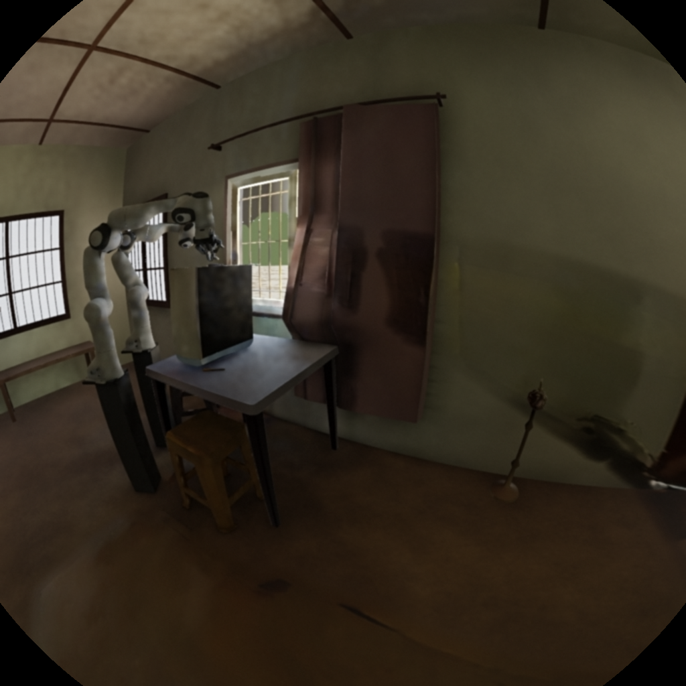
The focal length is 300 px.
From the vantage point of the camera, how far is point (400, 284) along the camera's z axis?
1.489 meters

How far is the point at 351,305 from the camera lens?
1496 millimetres

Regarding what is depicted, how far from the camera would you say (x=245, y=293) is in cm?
152.6

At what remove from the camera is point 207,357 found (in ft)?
4.268

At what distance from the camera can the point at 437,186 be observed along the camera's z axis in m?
1.295

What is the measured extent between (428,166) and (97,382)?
76.73 inches

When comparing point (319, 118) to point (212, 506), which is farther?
point (319, 118)

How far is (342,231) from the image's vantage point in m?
1.441

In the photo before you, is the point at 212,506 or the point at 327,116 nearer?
the point at 212,506

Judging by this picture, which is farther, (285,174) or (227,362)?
(285,174)

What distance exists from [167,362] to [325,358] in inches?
33.66

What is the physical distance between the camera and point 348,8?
891 mm

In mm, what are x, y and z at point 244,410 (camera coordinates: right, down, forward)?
(-364, 250, 1031)

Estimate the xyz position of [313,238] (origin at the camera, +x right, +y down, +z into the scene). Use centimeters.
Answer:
(-16.9, -59.6, 161.0)

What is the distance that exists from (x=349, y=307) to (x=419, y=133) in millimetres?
1020

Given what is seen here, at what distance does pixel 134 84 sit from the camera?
4.127ft

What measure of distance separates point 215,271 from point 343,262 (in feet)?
2.079
